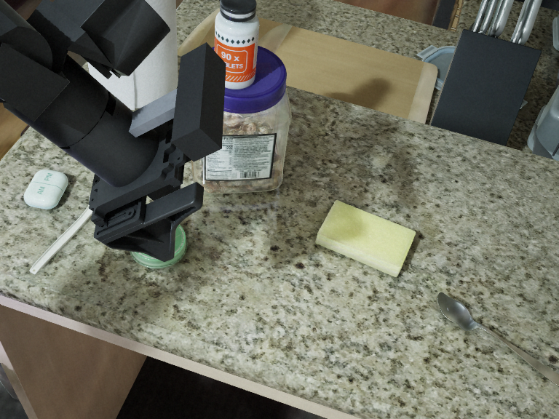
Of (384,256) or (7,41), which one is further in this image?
(384,256)

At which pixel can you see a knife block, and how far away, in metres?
(491,105), 1.052 metres

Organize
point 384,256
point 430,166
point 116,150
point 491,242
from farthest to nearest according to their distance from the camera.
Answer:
point 430,166 > point 491,242 > point 384,256 > point 116,150

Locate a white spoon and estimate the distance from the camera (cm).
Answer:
[54, 247], 81.0 cm

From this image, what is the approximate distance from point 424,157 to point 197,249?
38.3cm

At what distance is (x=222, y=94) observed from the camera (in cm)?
48.3

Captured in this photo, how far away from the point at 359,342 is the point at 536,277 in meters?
0.27

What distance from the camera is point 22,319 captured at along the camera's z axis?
1.01m

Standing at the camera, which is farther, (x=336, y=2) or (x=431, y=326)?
(x=336, y=2)

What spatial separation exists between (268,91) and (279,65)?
2.10 inches

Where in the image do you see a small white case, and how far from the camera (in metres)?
(47, 192), 0.843 metres

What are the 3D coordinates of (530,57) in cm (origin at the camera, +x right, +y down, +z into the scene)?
(39.8, -24.1, 102.4)

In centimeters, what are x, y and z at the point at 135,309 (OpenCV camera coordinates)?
(-17.1, 11.9, 76.8)

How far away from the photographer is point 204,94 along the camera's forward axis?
45.9 cm

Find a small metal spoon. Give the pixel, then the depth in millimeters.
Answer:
[451, 310], 799 millimeters

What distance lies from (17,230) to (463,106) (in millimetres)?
705

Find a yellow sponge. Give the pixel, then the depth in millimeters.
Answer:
(386,241), 843 millimeters

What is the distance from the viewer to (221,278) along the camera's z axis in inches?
31.83

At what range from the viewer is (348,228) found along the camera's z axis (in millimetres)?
852

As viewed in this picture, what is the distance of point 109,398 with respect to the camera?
1559mm

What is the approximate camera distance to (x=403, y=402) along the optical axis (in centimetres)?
72.4

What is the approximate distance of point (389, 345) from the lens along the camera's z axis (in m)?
0.77
